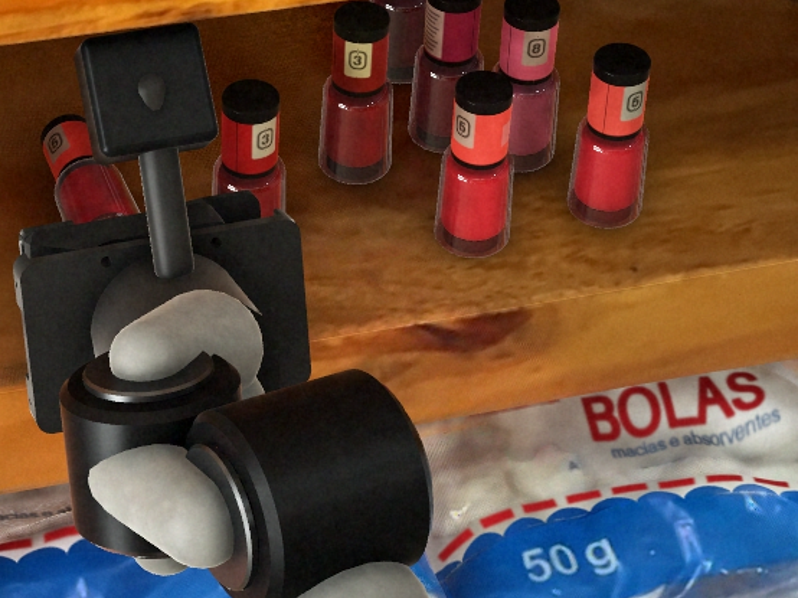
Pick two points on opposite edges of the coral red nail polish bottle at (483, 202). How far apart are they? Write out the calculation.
Physical span ≈ 2.8 cm
Opposite edges: (438, 199), (511, 205)
Span in the image = √((511 − 438)² + (205 − 199)²) = 73 px
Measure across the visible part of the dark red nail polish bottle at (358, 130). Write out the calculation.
Physical span ≈ 2.9 cm
Opposite edges: (320, 128), (391, 132)
Span in the image = √((391 − 320)² + (132 − 128)²) = 71 px
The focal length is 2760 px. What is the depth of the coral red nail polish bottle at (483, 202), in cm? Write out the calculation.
Distance = focal length × physical span ÷ span in the image = 2760 × 2.8 ÷ 73 = 105.9 cm
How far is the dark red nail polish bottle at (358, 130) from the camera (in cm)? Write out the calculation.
Distance = focal length × physical span ÷ span in the image = 2760 × 2.9 ÷ 71 = 112.7 cm
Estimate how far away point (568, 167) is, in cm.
112.2
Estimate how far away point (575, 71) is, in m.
1.173
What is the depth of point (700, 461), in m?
1.196
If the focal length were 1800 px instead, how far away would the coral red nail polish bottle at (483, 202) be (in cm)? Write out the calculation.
Distance = focal length × physical span ÷ span in the image = 1800 × 2.8 ÷ 73 = 69.0 cm
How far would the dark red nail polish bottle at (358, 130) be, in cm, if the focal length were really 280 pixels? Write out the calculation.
Distance = focal length × physical span ÷ span in the image = 280 × 2.9 ÷ 71 = 11.4 cm
